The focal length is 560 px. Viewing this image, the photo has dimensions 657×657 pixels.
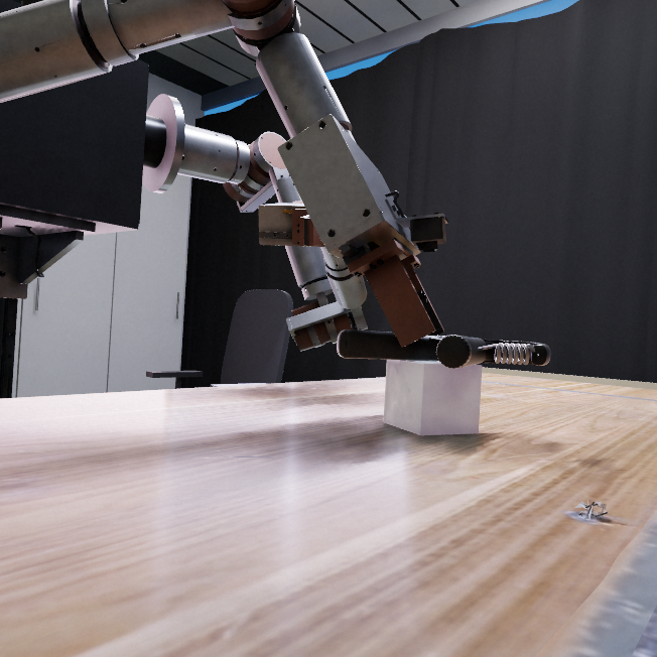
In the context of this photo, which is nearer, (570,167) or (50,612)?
(50,612)

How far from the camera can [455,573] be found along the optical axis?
170 millimetres

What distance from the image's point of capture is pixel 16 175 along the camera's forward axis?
30.75 inches

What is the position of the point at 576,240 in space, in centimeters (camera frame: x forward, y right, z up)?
(208.4, 94.1, 33.4)

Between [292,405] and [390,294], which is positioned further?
[292,405]

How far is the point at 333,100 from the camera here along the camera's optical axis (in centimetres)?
43.3

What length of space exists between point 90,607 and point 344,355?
0.29m

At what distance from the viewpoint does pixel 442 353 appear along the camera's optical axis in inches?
14.57

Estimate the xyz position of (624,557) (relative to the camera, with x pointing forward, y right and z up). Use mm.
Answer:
(188, 101, -78)

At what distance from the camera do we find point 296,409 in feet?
1.61

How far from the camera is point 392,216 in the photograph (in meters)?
0.41

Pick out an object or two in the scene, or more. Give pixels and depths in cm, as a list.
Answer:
- black grip strengthener (361, 347): 41.5 cm
- white block (441, 406): 40.0 cm

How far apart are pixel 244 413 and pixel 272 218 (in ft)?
0.82

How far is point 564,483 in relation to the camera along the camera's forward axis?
284 millimetres

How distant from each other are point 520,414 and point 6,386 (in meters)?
0.91

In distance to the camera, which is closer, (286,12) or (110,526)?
(110,526)

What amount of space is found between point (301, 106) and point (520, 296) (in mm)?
1970

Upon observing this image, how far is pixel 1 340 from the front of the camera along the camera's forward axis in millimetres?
1027
